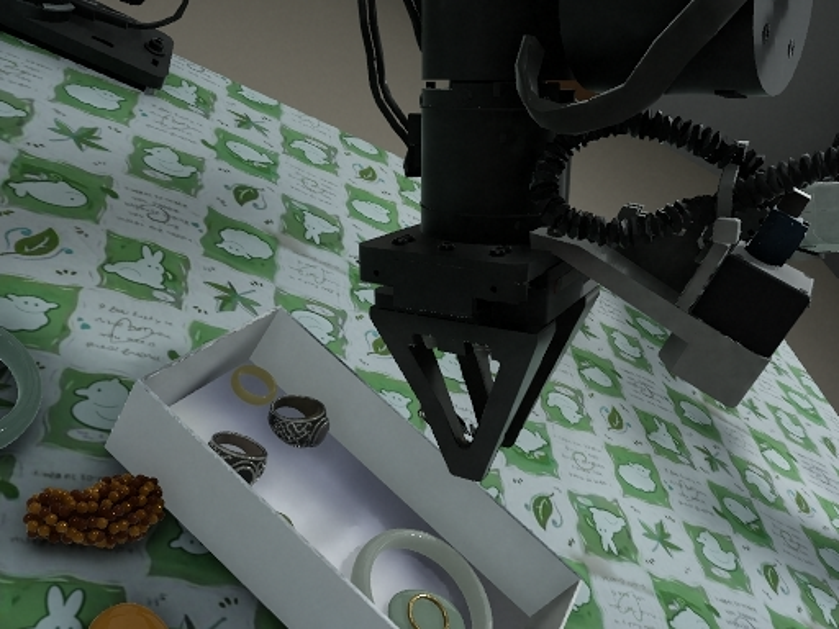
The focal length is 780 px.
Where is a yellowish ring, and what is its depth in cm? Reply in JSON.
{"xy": [240, 390], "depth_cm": 36.6}
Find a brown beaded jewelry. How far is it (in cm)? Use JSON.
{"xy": [136, 502], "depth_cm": 29.4}
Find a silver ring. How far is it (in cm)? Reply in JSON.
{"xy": [315, 420], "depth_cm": 36.2}
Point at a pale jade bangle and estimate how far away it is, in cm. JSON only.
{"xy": [362, 562], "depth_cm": 32.7}
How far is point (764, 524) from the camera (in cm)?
57.0
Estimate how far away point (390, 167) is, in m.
0.658
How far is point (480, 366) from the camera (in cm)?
34.2
